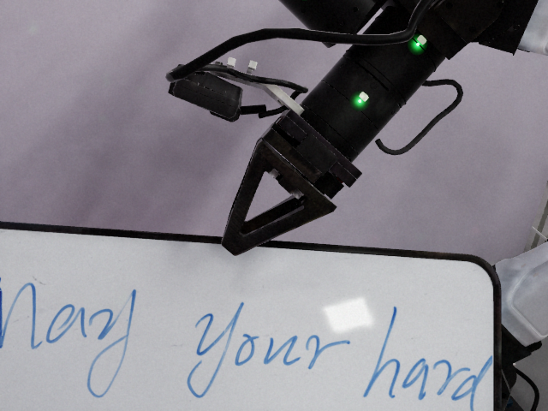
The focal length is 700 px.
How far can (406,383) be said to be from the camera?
0.518 metres

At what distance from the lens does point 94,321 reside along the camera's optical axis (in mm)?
517

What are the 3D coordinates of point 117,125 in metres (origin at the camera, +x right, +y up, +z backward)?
(-0.137, 0.070, -0.618)

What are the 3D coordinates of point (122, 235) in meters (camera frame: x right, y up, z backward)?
(-0.114, -0.023, -0.530)

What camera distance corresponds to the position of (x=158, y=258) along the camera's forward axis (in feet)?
1.735

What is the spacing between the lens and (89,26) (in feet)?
1.845

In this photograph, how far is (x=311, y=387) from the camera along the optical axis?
0.514 m

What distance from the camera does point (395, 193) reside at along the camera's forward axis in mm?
795

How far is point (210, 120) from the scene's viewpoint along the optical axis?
2.137ft

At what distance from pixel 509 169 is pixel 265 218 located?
16.41 inches

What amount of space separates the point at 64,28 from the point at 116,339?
246mm

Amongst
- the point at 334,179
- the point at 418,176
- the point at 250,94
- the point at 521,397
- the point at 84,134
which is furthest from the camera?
the point at 418,176

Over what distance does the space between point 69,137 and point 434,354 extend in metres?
0.351

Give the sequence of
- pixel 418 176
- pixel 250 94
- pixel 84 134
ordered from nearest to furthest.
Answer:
pixel 84 134, pixel 250 94, pixel 418 176

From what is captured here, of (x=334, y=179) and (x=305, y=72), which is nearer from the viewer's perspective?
(x=334, y=179)

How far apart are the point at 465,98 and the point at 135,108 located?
14.07 inches

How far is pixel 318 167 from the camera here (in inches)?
18.51

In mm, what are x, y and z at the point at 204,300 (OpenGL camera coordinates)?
(-52, -70, -524)

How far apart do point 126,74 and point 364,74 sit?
0.217m

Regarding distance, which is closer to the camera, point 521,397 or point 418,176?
point 521,397

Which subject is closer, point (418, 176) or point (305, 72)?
point (305, 72)

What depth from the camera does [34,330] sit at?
514mm

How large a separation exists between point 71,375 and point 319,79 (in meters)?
0.350
